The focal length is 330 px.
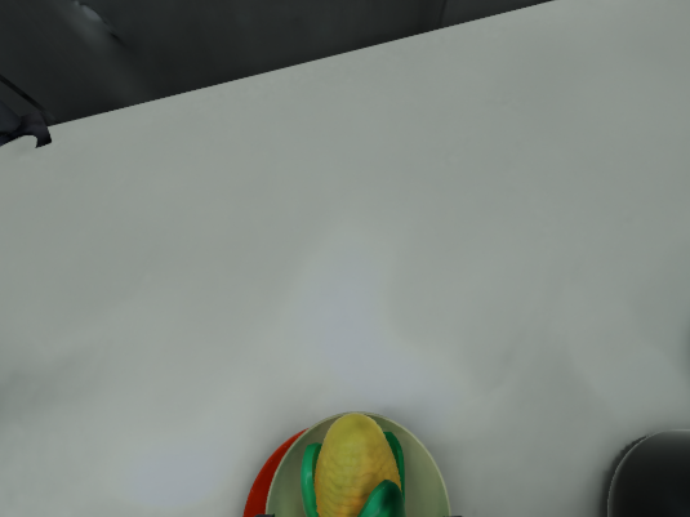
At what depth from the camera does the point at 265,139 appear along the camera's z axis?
11.43 inches

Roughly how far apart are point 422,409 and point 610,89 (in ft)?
1.127

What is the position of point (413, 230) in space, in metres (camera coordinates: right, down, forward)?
(0.053, -0.021, 0.250)

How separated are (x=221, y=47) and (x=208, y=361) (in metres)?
0.526

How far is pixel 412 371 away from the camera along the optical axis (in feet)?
0.683

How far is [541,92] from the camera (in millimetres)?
306

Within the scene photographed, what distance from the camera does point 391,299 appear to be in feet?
0.748

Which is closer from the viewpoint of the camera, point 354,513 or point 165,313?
point 354,513

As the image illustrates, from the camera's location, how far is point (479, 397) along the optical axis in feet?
0.658

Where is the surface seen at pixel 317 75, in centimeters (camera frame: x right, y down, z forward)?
(-2.5, -17.6, 32.2)

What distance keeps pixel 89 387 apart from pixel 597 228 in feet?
1.205

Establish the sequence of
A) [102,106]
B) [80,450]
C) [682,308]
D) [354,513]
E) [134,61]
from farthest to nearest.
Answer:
[102,106] > [134,61] > [682,308] > [80,450] > [354,513]

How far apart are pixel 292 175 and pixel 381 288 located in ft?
0.391

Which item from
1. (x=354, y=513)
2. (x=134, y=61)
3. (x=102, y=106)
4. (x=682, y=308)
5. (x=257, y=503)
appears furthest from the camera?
(x=102, y=106)

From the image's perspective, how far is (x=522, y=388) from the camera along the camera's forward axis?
20.2 centimetres

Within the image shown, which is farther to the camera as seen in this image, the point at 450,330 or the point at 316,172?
the point at 316,172

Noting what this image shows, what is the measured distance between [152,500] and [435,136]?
1.047 ft

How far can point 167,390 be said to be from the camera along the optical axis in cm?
20.9

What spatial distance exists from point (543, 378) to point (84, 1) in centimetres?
61.4

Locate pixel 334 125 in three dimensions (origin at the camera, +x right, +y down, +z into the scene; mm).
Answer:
(-8, -117, 295)

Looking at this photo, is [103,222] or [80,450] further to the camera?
[103,222]

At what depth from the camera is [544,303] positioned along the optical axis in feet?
0.732

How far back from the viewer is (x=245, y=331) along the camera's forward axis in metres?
0.222
